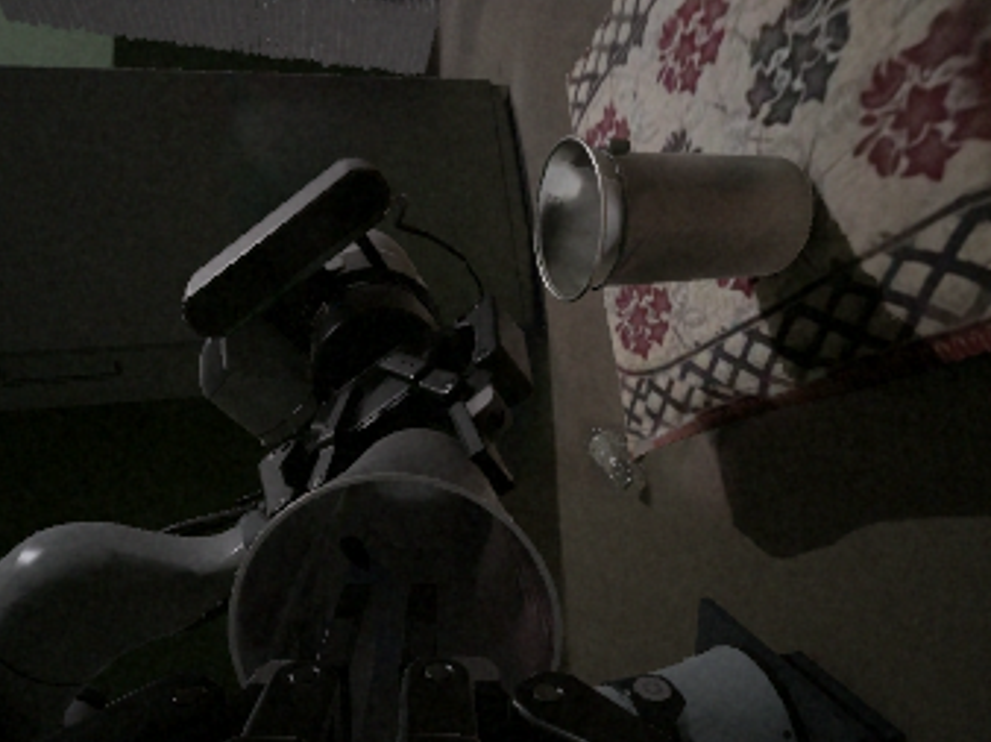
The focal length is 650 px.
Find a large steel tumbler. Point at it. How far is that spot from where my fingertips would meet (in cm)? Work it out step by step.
Where the fingertips would meet: at (391, 623), depth ≈ 15.8 cm
Large steel tumbler: at (584, 195), depth ≈ 51.7 cm
Ahead = object depth − fingertip depth = 51.7 − 15.8 = 35.9 cm
Right of the fingertips ≈ 12.9 cm
Down from the fingertips ≈ -21.5 cm
Total distance = √(ahead² + right² + down²) = √(35.9² + 12.9² + (-21.5)²) = 43.8 cm
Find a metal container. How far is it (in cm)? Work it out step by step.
Pixel: (725, 227)
Edge pixels: (701, 280), (704, 152)
Size in the image = √((704 − 701)² + (280 − 152)²) = 128 px
Actual size ≈ 9.1 cm
Distance from the camera = focal length × actual size ÷ size in the image = 650 × 9.1 ÷ 128 = 46.2 cm
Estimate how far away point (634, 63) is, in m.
0.690
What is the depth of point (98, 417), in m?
1.650
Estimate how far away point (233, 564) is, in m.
0.493
